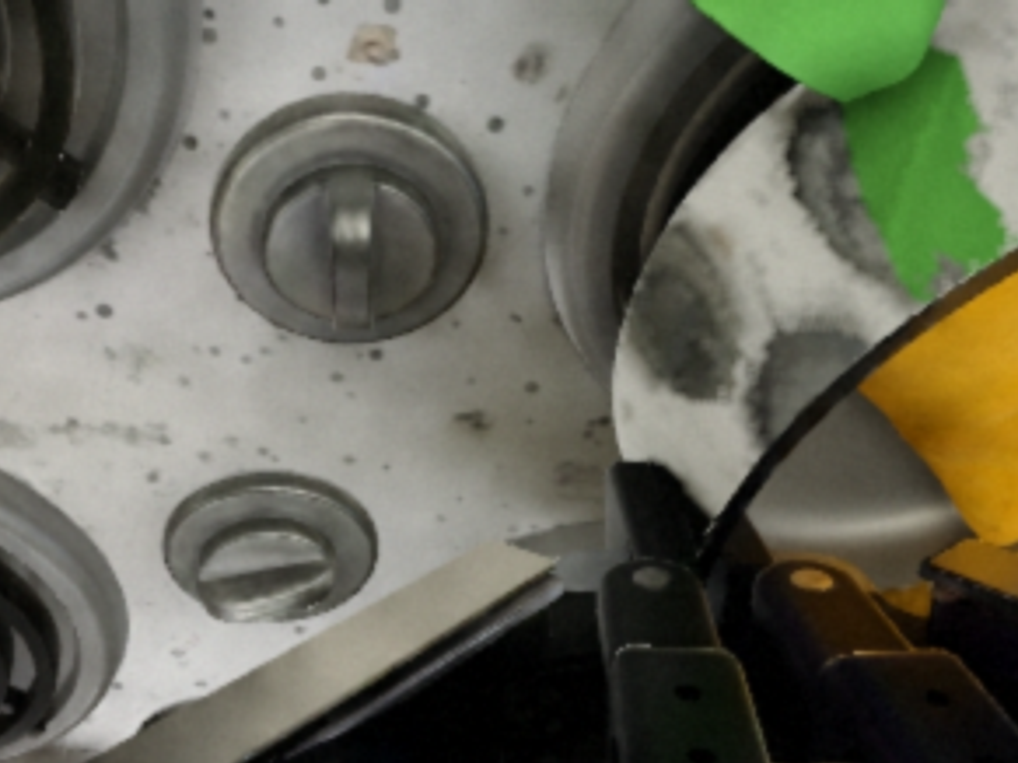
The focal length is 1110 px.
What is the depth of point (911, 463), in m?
0.222
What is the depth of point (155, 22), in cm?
17.5
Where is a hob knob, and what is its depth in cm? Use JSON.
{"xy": [348, 271], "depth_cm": 20.0}
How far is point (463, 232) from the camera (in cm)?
21.3
